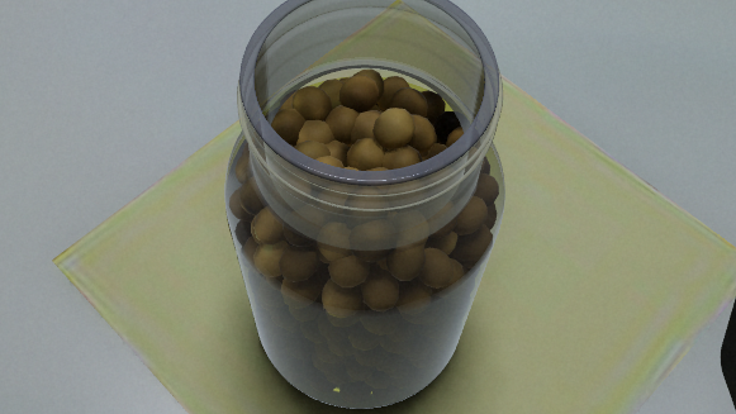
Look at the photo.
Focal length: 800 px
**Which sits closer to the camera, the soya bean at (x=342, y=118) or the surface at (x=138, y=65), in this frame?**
the soya bean at (x=342, y=118)

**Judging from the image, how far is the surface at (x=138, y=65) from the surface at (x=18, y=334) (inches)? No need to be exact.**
3 inches

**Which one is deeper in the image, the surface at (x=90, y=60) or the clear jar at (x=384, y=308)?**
the surface at (x=90, y=60)

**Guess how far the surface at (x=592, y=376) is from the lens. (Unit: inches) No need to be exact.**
7 inches

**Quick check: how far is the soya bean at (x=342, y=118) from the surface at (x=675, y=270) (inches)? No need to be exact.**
4 inches

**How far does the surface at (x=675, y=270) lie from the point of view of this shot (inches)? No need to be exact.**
8 inches

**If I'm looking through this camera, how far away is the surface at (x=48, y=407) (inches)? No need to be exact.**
7 inches

